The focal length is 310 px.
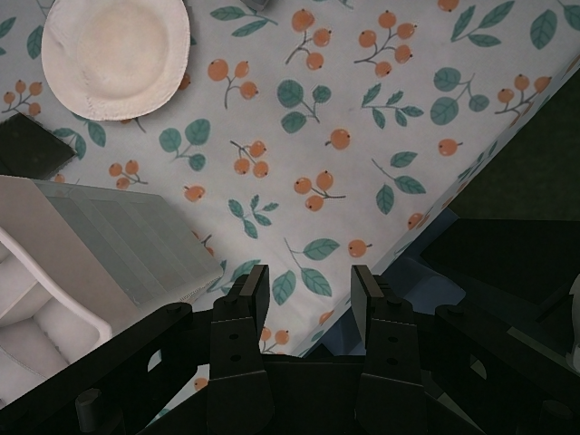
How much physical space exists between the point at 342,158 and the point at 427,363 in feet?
1.017

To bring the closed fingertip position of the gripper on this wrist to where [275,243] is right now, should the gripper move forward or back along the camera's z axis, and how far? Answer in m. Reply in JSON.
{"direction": "forward", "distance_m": 0.247}

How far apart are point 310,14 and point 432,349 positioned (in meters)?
0.415

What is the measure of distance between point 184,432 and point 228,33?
446 mm

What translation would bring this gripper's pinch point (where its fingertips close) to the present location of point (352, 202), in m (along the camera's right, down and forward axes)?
(0.067, -0.052, 0.235)

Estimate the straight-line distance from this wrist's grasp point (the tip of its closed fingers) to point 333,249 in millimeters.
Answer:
242

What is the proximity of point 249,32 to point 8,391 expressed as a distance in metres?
0.431

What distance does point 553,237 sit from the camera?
44.5 cm

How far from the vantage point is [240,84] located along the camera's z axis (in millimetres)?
403

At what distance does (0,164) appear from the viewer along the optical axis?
43.5cm

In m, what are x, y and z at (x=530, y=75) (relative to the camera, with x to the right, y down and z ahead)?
(0.278, -0.164, 0.361)

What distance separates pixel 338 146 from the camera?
388 mm

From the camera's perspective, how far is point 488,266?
0.516 meters

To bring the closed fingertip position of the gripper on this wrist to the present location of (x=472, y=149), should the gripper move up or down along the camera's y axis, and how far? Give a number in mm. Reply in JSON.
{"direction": "up", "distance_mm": 114}

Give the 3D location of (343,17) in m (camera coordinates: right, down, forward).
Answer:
(0.065, -0.247, 0.387)

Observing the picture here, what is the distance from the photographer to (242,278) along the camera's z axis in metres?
0.146

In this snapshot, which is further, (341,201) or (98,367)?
(341,201)

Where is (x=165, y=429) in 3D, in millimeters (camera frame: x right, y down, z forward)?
(-25, 42, 62)

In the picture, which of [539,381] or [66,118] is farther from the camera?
[66,118]

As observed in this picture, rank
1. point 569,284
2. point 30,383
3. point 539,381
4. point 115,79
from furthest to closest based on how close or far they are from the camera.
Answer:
point 115,79 > point 569,284 > point 30,383 > point 539,381

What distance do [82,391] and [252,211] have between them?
0.333 m

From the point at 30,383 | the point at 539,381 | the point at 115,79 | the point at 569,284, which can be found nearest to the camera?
the point at 539,381

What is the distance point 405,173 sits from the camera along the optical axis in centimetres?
37.9

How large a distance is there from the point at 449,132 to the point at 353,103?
11.9cm

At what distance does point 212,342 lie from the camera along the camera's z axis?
81mm

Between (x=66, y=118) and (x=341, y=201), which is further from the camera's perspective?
(x=66, y=118)

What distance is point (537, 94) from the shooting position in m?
0.363
